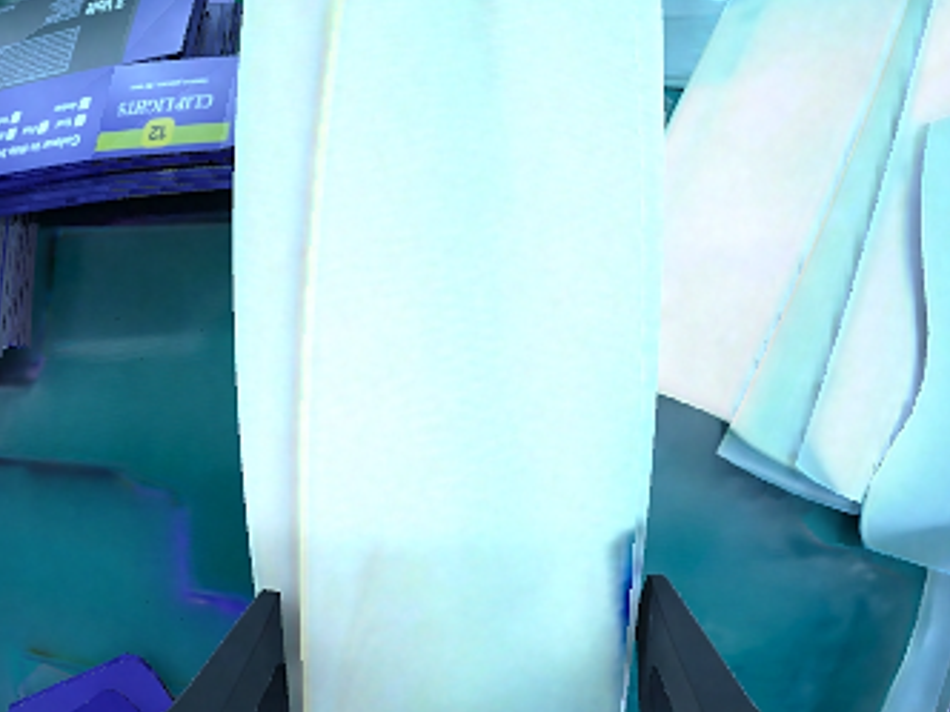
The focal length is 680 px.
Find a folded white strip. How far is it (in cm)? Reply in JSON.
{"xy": [439, 321], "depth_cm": 9.8}
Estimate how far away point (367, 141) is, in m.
0.099
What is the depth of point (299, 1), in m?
0.105
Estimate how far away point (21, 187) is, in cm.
18.2
